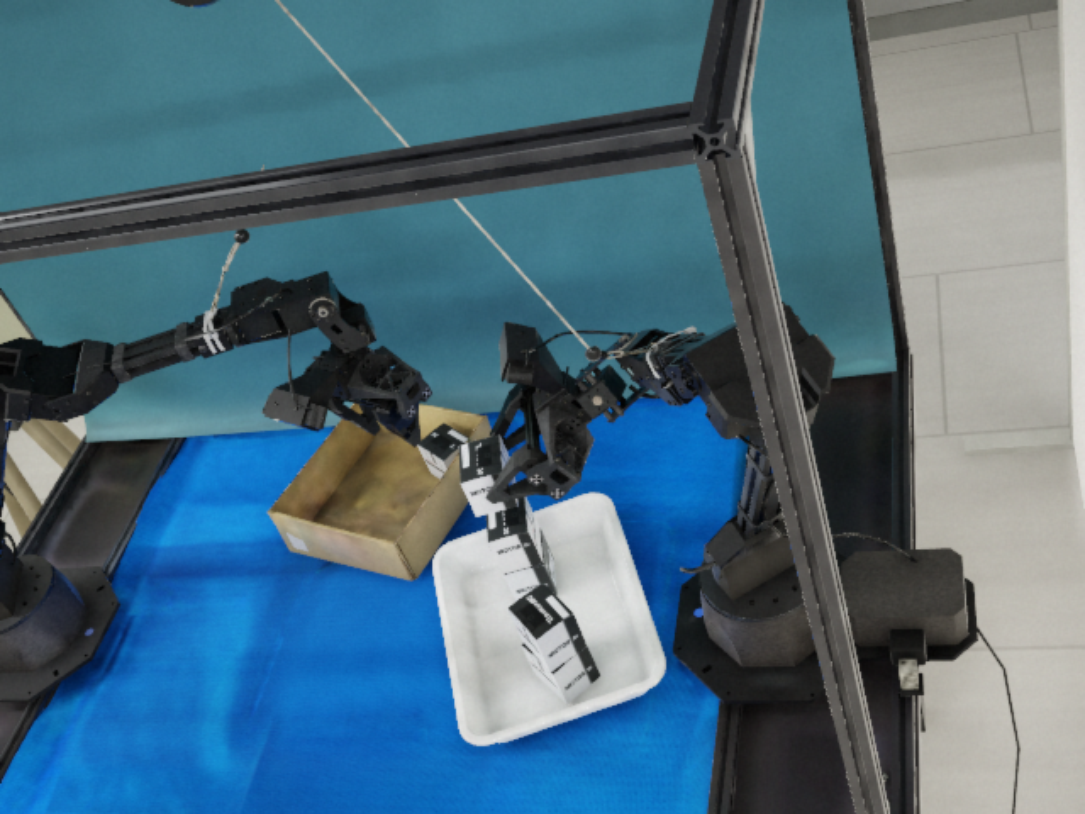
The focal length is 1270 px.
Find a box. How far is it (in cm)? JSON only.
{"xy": [541, 636], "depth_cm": 127.1}
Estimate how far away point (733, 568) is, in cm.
120.7
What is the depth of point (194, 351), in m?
1.363
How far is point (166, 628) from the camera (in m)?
1.603
